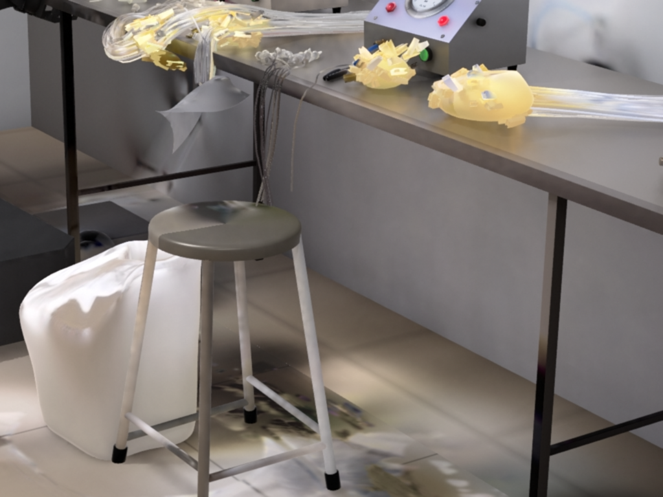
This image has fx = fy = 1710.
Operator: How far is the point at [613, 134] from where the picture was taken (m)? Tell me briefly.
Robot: The depth of the point at [613, 134] is 3.06 metres.
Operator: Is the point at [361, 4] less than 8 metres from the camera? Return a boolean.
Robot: True
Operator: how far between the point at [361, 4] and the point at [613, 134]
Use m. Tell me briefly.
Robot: The 3D distance between the point at [361, 4] and the point at [613, 134] comes to 1.25 metres.
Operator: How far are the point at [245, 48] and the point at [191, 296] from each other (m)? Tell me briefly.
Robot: From the point at [245, 48] to the point at [191, 296] it is 0.54 metres.
